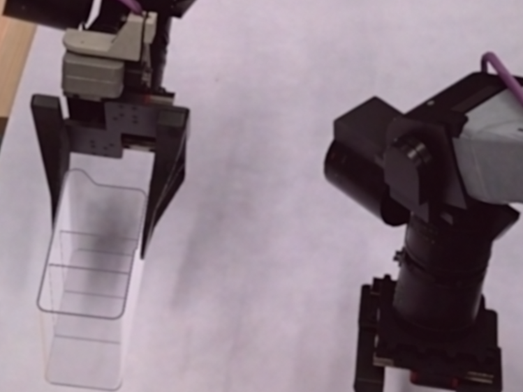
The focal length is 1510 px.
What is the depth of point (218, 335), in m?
1.173
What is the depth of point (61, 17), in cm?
112.5
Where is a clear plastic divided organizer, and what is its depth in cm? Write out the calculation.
Pixel: (66, 303)
Edges: (71, 387), (107, 184)
Size in pixels = √((107 - 71)² + (387 - 184)²) = 206 px
Actual size ≈ 15.3 cm
Depth = focal length × actual size / size in pixels = 1510 × 15.3 / 206 = 112.2 cm
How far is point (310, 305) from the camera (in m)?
1.195
